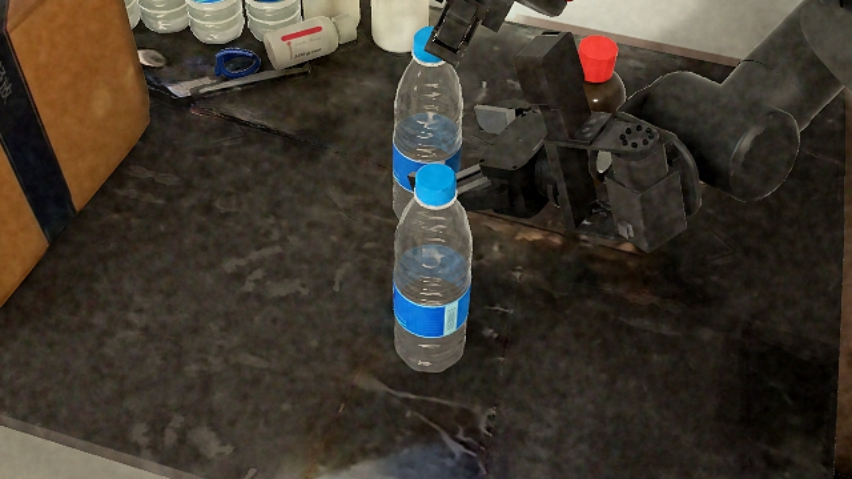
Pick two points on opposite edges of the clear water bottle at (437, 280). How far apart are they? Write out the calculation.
Actual size ≈ 6.3 cm
Endpoints: (392, 279), (470, 281)
Apparent size = √((470 − 392)² + (281 − 279)²) = 78 px
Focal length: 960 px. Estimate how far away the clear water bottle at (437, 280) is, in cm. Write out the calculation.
Distance from the camera = focal length × actual size / apparent size = 960 × 6.3 / 78 = 77.5 cm
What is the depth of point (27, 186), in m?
0.86
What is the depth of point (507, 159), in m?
0.80
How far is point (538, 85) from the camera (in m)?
0.73
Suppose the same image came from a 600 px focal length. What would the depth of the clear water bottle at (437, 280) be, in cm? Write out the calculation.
Distance from the camera = focal length × actual size / apparent size = 600 × 6.3 / 78 = 48.5 cm
